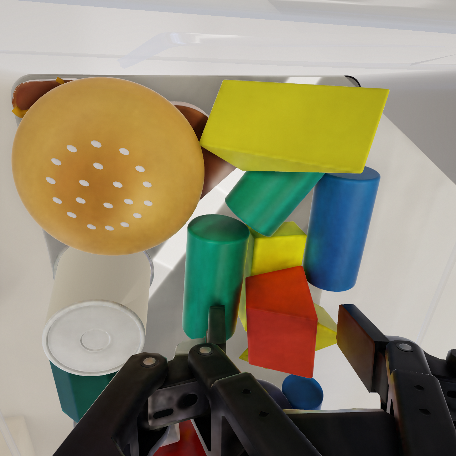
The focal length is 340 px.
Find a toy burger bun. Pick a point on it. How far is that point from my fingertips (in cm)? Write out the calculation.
Where the fingertips would meet: at (279, 319), depth ~ 16.8 cm
Toy burger bun: at (92, 184), depth ~ 12.1 cm
Ahead = object depth - fingertip depth = 12.1 - 16.8 = -4.7 cm
Right of the fingertips ~ -7.4 cm
Down from the fingertips ~ -6.0 cm
Total distance = sqrt(ahead**2 + right**2 + down**2) = sqrt((-4.7)**2 + (-7.4)**2 + (-6.0)**2) = 10.6 cm
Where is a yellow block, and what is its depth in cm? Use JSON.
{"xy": [321, 133], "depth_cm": 11.5}
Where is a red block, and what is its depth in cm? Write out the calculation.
Pixel: (285, 342)
Edges: (279, 270), (284, 372)
Span in the image = sqrt((284 - 279)**2 + (372 - 270)**2) = 102 px
True span ~ 5.0 cm
Depth = focal length * true span / span in the image = 340 * 5.0 / 102 = 16.7 cm
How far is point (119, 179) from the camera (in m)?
0.122
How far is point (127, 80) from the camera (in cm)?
12.1
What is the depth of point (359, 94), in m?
0.112
